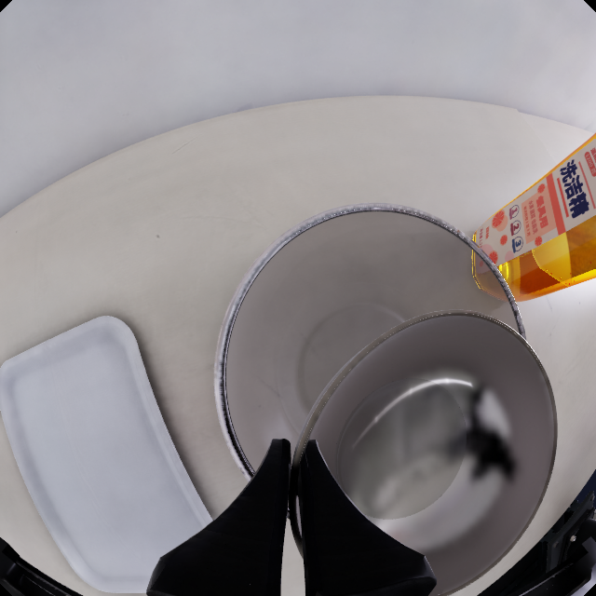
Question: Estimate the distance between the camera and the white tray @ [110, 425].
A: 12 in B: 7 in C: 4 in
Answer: B: 7 in

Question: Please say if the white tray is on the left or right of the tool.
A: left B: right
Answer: A: left

